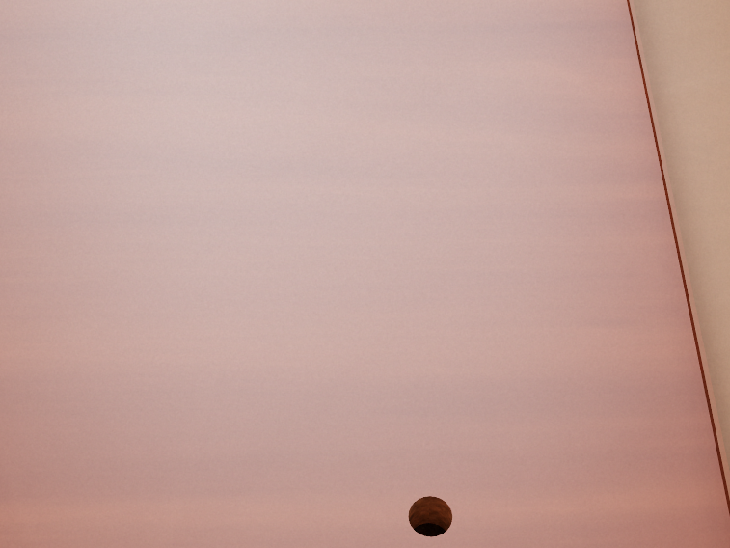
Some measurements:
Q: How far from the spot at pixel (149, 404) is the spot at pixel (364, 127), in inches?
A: approx 3.4 in
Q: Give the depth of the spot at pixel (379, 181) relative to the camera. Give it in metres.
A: Roughly 0.248 m.
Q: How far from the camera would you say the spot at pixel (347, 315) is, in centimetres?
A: That's 22.6 cm.
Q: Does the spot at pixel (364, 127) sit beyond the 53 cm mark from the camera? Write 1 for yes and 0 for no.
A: 0
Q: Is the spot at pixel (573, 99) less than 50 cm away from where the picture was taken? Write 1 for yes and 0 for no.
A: 1
